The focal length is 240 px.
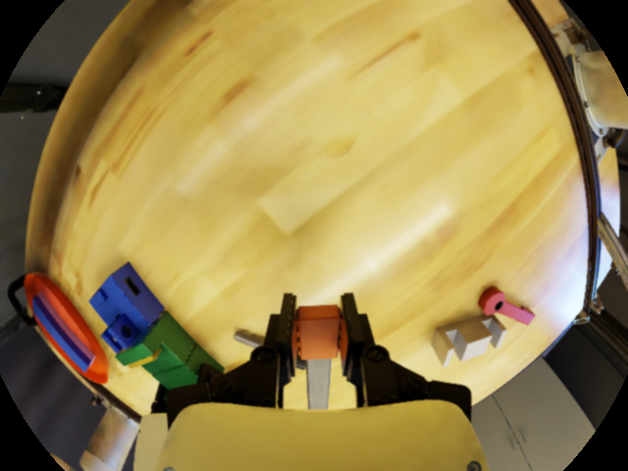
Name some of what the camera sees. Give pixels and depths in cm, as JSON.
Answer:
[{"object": "lever", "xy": [497, 304], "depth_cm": 19.6}, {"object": "blue rectangular block", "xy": [83, 353], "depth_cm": 23.2}]

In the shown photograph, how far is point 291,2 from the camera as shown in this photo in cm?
11.6

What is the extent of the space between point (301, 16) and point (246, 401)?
22.7cm

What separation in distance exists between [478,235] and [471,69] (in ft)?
0.483

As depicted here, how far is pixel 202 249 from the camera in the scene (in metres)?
0.184

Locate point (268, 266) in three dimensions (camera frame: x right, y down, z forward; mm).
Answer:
(-37, 25, 188)

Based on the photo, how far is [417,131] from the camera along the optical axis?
15.1 cm

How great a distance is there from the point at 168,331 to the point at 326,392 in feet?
0.536

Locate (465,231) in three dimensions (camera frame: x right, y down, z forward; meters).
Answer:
(0.132, -0.004, 0.177)

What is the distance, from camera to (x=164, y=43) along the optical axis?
0.122 meters

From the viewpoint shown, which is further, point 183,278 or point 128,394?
point 128,394

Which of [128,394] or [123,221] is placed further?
[128,394]

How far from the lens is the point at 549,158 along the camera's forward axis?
149 millimetres

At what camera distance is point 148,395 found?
285mm

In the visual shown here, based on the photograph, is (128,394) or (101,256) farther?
(128,394)

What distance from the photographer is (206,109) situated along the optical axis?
14.6 cm

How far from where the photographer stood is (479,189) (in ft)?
0.540

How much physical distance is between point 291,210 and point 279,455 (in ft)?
0.495
